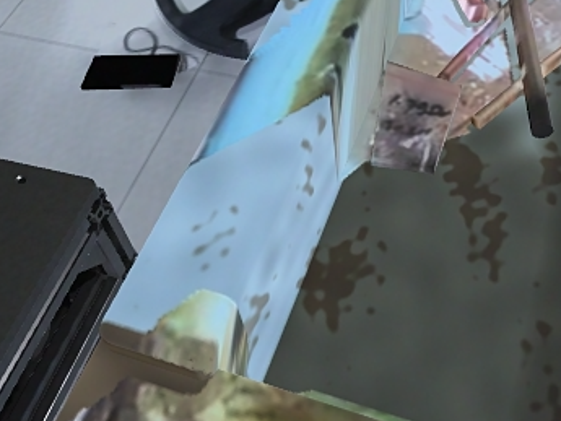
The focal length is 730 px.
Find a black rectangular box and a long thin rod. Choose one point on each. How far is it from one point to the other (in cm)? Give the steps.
Black rectangular box: pixel (129, 69), depth ≈ 115.1 cm
Long thin rod: pixel (522, 44), depth ≈ 28.4 cm
Gap across the image ≈ 37.0 cm
Depth gap = 115.1 − 28.4 = 86.7 cm
Distance = √(gap across the image² + depth gap²) = √(37.0² + 86.7²) = 94.3 cm
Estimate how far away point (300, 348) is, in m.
0.232
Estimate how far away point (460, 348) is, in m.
0.226
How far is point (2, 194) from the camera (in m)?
0.550
